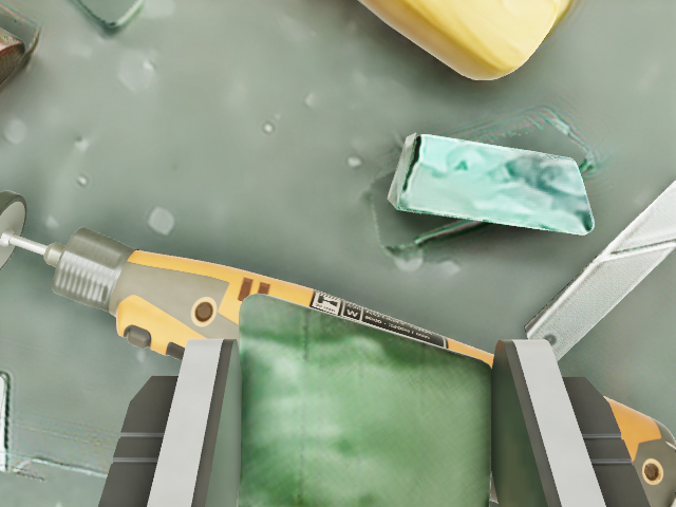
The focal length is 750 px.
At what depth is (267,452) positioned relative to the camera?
0.115 m

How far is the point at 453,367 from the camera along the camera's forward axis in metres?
0.116

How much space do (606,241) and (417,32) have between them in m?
0.105

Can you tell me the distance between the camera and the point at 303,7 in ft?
0.851

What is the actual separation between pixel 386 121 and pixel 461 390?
163 mm

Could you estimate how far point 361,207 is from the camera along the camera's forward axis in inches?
10.51

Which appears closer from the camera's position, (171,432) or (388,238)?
(171,432)

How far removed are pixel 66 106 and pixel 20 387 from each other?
0.335ft

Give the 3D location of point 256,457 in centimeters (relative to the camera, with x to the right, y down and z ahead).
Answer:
(-1.3, 3.1, 11.5)

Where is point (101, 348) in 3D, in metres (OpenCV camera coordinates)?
(-0.085, 0.034, 0.271)

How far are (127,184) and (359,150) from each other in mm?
83

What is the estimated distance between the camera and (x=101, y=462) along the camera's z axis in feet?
0.902

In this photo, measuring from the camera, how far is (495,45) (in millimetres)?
220

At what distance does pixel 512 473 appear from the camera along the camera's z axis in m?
0.102

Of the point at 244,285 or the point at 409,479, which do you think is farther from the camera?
the point at 244,285

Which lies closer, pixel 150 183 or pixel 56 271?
pixel 56 271

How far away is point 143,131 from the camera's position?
0.263 metres
